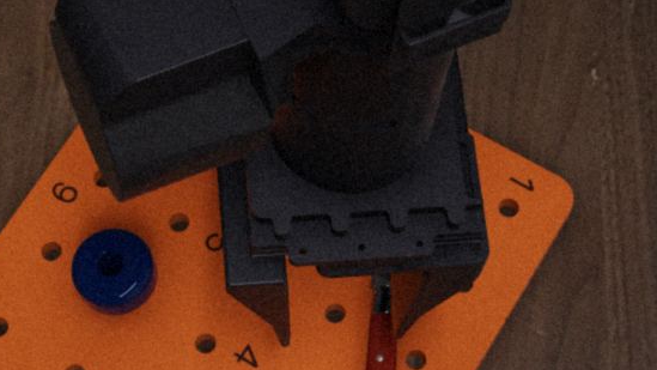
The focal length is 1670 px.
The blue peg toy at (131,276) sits 67 centimetres from the camera.
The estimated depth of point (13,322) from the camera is 71 centimetres.
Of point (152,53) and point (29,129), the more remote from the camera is point (29,129).
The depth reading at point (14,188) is 74 centimetres.
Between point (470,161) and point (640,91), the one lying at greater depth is point (640,91).
